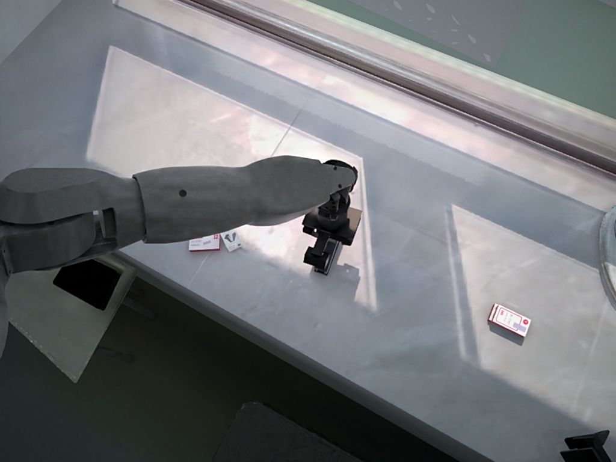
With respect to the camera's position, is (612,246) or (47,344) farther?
(47,344)

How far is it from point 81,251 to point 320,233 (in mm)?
416

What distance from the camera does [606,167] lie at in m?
1.054

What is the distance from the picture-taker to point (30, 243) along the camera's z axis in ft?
1.666

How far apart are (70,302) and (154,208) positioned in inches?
34.89

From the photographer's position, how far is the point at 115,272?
1.283m

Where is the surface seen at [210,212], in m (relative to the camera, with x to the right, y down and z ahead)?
(-0.133, -0.025, 0.616)

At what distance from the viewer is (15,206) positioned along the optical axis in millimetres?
502

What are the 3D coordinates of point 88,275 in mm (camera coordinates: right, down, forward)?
(-619, 127, 1282)

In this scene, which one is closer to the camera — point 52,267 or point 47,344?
point 52,267

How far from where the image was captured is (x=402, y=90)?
116.4 cm

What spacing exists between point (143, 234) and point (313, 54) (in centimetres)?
81.7

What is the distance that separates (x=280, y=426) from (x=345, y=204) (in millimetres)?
865

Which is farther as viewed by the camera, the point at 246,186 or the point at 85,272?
the point at 85,272

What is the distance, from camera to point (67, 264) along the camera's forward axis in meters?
0.556

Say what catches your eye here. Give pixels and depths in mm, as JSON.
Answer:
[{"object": "small white box", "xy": [227, 237], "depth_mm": 1007}, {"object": "staple box", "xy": [500, 318], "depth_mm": 925}, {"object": "black slab", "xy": [96, 287], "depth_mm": 1269}]

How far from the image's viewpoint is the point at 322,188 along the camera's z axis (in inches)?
27.58

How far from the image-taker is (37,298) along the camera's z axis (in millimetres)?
1297
